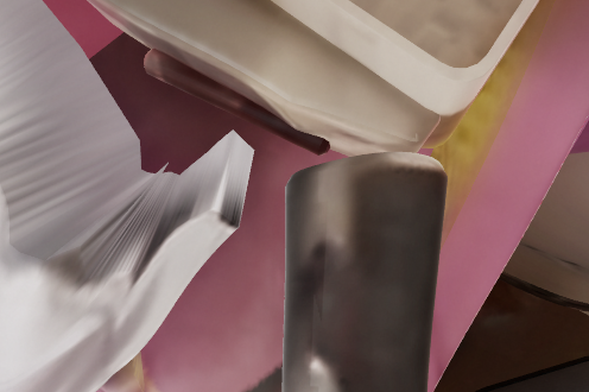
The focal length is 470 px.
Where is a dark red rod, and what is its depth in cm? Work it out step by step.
Pixel: (183, 75)
Edges: (145, 57), (324, 153)
Size in pixels = √((324 - 145)² + (153 - 57)²) = 203 px
Actual size ≈ 7.2 cm
Distance from the camera = focal length × actual size / size in pixels = 470 × 7.2 / 203 = 16.7 cm
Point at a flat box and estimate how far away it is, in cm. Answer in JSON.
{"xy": [239, 56], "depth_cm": 14.0}
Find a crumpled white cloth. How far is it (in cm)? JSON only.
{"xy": [0, 229], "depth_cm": 10.5}
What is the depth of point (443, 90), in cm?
12.3
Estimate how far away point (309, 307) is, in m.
0.132
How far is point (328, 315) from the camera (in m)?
0.128
